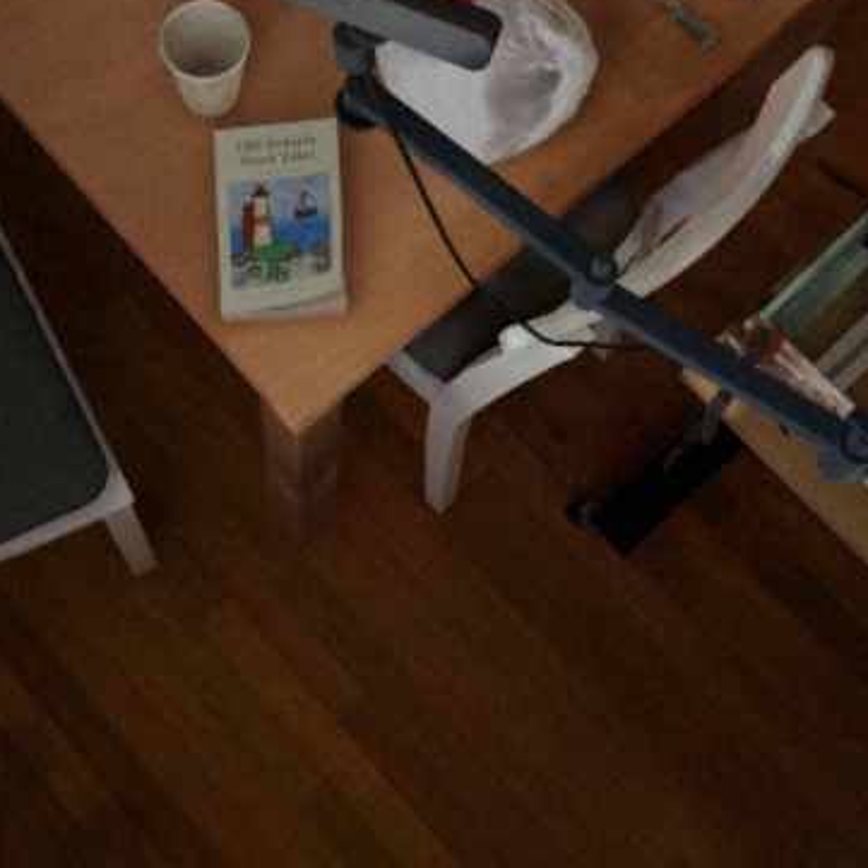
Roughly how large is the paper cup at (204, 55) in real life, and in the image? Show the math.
True size ≈ 12.1 cm
Edge pixels: (204, 0), (204, 115)
Apparent size = 115 − 0 = 115 px
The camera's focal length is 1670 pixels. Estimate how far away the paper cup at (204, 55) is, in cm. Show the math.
Distance = focal length × true size / apparent size = 1670 × 12.1 / 115 = 175.7 cm
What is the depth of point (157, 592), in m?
2.303
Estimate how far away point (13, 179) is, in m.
2.505
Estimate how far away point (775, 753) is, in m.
2.247
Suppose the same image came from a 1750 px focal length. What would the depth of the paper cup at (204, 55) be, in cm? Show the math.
Distance = focal length × true size / apparent size = 1750 × 12.1 / 115 = 184.1 cm
